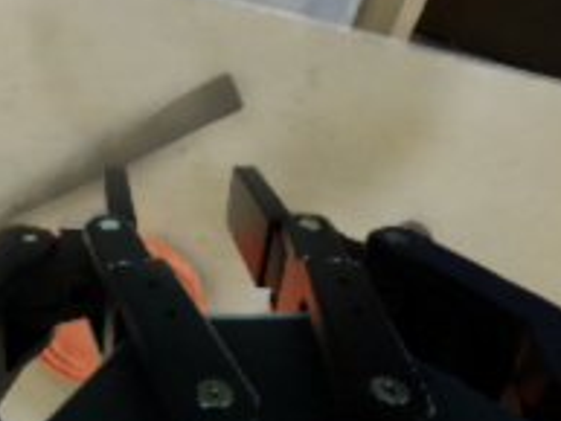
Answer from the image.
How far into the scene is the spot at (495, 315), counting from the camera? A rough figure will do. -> 12 centimeters
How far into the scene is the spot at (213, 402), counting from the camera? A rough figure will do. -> 7 centimeters
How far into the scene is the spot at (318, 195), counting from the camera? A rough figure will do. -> 27 centimeters
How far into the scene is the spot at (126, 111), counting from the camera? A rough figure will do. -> 22 centimeters
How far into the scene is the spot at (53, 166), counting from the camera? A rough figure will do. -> 22 centimeters
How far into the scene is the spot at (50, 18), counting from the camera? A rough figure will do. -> 19 centimeters
